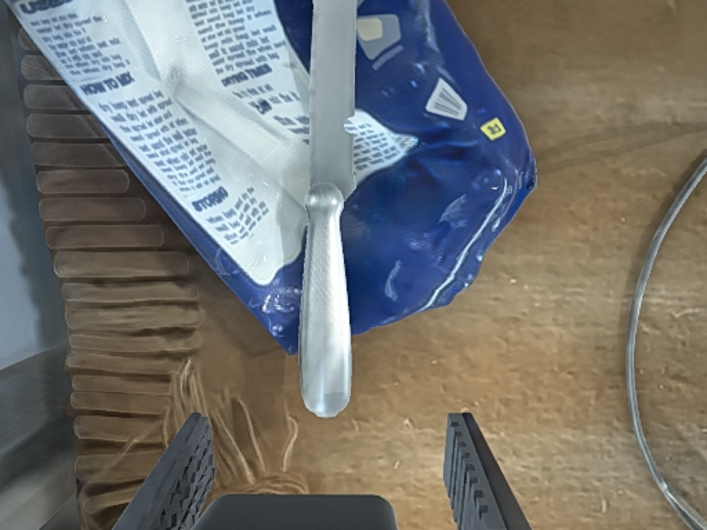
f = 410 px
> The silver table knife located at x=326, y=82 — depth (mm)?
Roughly 177mm from the viewpoint.
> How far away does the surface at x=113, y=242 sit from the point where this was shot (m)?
0.209m.
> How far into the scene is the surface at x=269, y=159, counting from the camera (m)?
I'd estimate 0.192m.
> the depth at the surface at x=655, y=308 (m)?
It's about 0.233m away.
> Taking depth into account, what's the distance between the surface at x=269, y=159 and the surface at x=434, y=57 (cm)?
Somewhere around 8.9cm.
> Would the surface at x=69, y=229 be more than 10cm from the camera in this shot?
yep
